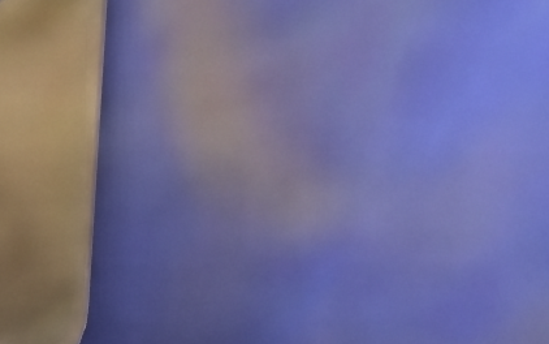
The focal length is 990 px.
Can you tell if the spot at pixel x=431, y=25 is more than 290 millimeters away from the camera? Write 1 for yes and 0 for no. 0
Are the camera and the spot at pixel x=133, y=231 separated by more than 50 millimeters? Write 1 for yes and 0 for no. 1
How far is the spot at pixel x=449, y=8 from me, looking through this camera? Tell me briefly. It's roughly 117 millimeters from the lens.
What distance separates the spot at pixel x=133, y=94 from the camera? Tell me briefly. Roughly 118 millimeters from the viewpoint.
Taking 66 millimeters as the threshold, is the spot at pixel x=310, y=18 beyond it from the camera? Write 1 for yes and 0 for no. 1
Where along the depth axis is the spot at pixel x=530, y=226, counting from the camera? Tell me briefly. It's about 131 millimeters away.
